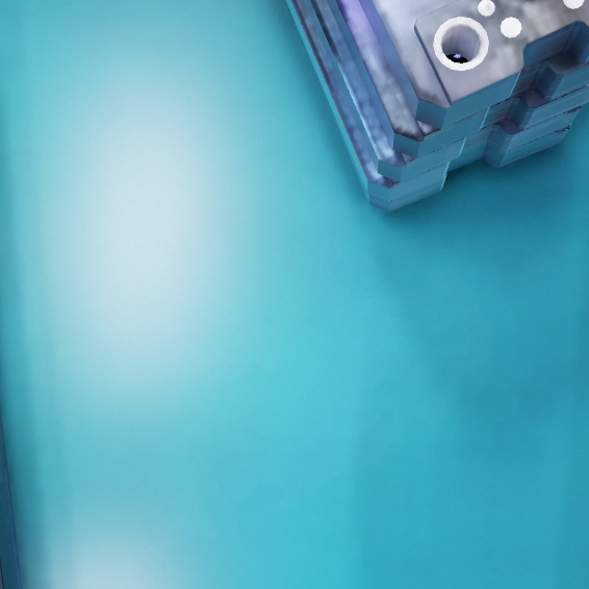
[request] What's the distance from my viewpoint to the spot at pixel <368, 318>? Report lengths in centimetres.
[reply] Roughly 21.4 cm.
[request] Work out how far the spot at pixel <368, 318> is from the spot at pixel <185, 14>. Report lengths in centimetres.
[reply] Around 9.6 cm, point to point.
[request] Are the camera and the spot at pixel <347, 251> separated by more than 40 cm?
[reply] No.
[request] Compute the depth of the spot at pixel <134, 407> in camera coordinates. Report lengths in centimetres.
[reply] Roughly 21.5 cm from the viewpoint.
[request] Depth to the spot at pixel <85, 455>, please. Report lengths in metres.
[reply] 0.215 m or so.
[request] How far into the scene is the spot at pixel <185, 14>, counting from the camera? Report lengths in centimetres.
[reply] 23.1 cm, roughly.
